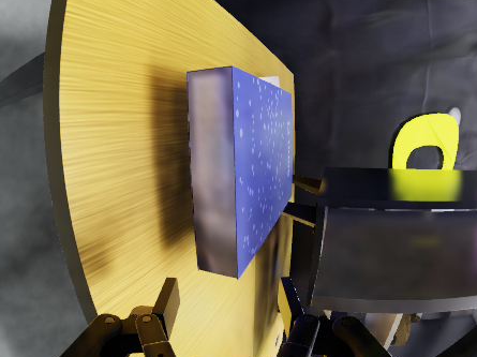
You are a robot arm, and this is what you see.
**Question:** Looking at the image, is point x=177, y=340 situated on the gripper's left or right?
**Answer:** Left

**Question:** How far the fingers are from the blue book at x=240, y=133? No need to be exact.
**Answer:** 11cm

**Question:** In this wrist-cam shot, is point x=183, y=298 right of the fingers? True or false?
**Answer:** False

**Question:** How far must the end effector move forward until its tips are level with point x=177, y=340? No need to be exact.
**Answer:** 7cm

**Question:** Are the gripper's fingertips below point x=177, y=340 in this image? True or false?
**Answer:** False

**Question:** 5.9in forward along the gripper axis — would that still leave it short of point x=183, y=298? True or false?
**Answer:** False

